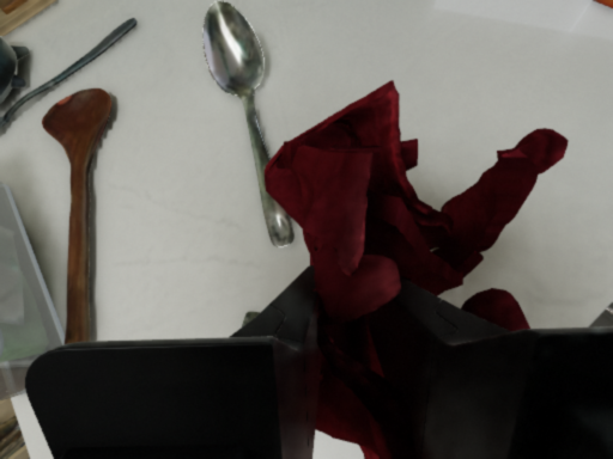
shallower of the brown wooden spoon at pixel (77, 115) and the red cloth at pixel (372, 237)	the red cloth
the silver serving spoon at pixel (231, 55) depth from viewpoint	33 cm
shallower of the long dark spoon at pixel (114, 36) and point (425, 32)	point (425, 32)
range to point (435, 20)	31 cm
